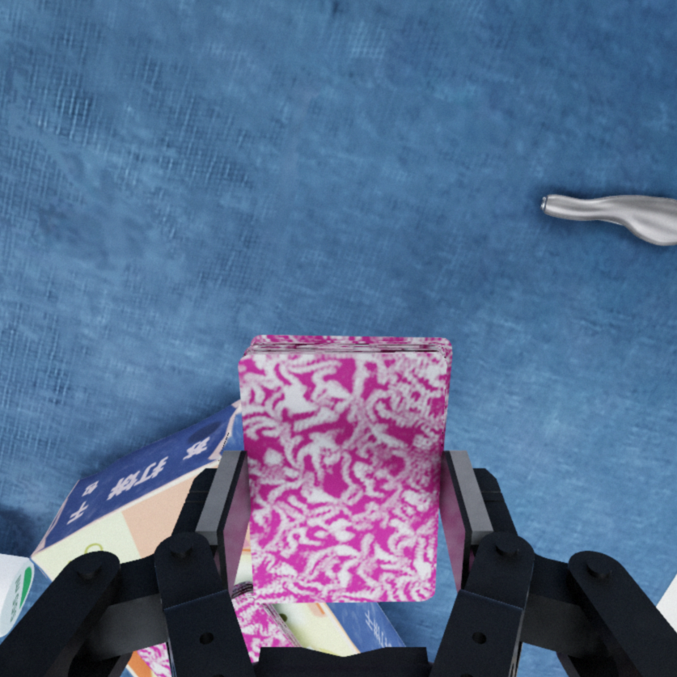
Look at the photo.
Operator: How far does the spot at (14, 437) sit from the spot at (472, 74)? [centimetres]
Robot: I get 25.9 cm.
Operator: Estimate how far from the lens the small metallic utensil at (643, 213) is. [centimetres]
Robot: Around 23.9 cm.
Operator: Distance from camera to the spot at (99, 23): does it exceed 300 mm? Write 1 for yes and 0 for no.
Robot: 0
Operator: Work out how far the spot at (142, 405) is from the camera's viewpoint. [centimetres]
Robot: Looks like 28.1 cm.
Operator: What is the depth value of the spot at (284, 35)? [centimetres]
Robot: I'd estimate 22.3 cm.
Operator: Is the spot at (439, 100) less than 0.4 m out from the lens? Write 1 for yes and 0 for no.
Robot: 1
